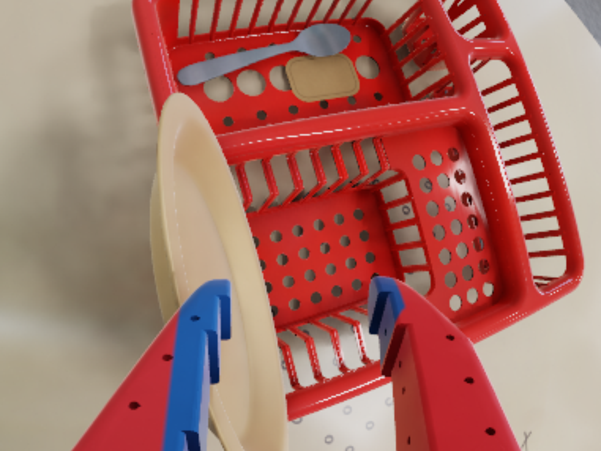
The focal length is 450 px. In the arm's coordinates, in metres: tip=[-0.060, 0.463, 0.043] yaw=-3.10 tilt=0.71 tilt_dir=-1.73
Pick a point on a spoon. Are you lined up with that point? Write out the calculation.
Spoon: pixel (332, 35)
Where the gripper would land if lowered vertically: (219, 284)
Gap right in the image ≈ 0.099 m
Gap up in the image ≈ 0.192 m
Image right, in the arm's axes = (cos(yaw), sin(yaw)) = (cos(-3.10), sin(-3.10)) = (-0.999, -0.042)
Image up, in the arm's axes = (-sin(yaw), cos(yaw)) = (0.042, -0.999)
Move = gap right × image right + gap up × image up = 0.099 × (-0.999, -0.042) + 0.192 × (0.042, -0.999) = (-0.091, -0.196) m
Goal = tip + move = (-0.060, 0.463) + (-0.091, -0.196) = (-0.151, 0.267) m
Distance to move = √((-0.091)² + (-0.196)²) = 0.216 m
Lined up (within 0.02 m)? 0.216 ≥ 0.02, so no
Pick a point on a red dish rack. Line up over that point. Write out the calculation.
Red dish rack: pixel (455, 122)
Where the gripper would land if lowered vertically: (219, 284)
Gap right in the image ≈ 0.167 m
Gap up in the image ≈ 0.108 m
Image right, in the arm's axes = (cos(yaw), sin(yaw)) = (cos(-3.10), sin(-3.10)) = (-0.999, -0.042)
Image up, in the arm's axes = (-sin(yaw), cos(yaw)) = (0.042, -0.999)
Move = gap right × image right + gap up × image up = 0.167 × (-0.999, -0.042) + 0.108 × (0.042, -0.999) = (-0.162, -0.115) m
Goal = tip + move = (-0.060, 0.463) + (-0.162, -0.115) = (-0.222, 0.348) m
Distance to move = √((-0.162)² + (-0.115)²) = 0.199 m
Lined up already (within 0.02 m)? 0.199 ≥ 0.02, so no
